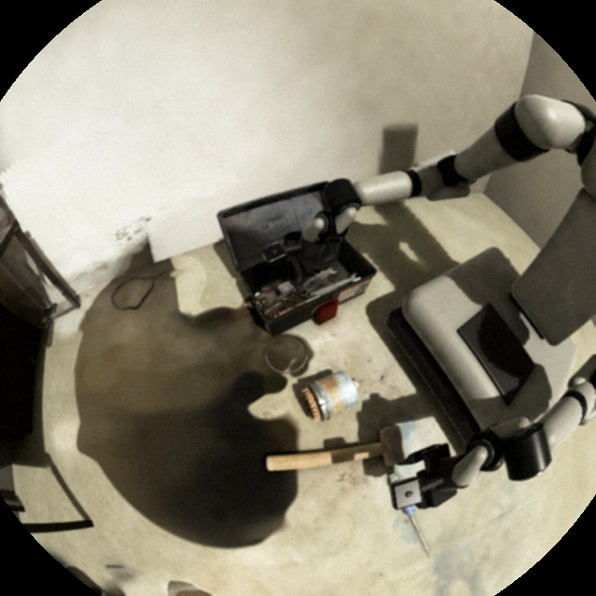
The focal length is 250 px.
Q: In this photo, does the hammer @ [389, 437] lie less than 0.21 m from the point the shot was taken from? Answer yes or no.
A: no
Q: How far away from the viewer does the rusty metal cylinder @ [324, 394] sit?
A: 0.458 m
Q: Could you estimate how far the spot at [514, 127] is from the camera?
A: 0.187 m
